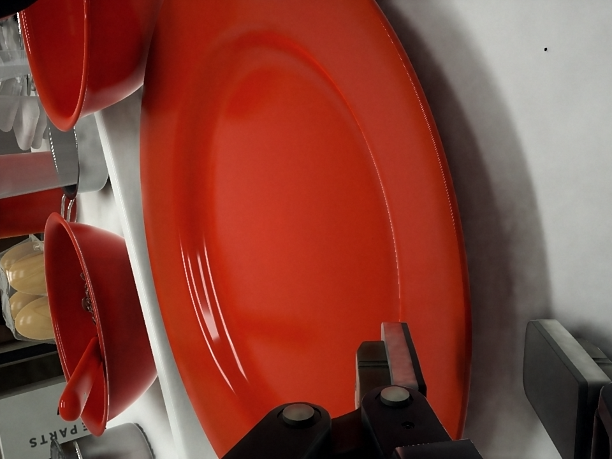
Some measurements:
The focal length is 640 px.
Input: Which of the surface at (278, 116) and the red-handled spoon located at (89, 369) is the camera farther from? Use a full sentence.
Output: Of the surface at (278, 116) and the red-handled spoon located at (89, 369), the one with the larger depth is the red-handled spoon located at (89, 369).
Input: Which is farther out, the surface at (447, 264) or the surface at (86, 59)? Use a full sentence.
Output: Of the surface at (447, 264) and the surface at (86, 59), the camera is farther from the surface at (86, 59).
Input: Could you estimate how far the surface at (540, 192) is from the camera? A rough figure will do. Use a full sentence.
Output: Measured from the camera, the surface at (540, 192) is 0.17 meters away.
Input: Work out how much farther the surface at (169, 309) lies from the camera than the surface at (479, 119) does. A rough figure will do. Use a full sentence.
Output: Relative to the camera, the surface at (169, 309) is deeper than the surface at (479, 119) by 0.19 meters.
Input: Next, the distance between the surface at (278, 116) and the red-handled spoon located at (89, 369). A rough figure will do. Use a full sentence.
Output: The 3D distance between the surface at (278, 116) and the red-handled spoon located at (89, 369) comes to 0.21 meters.
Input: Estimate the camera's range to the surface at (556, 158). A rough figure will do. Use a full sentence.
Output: The range from the camera to the surface at (556, 158) is 0.16 meters.
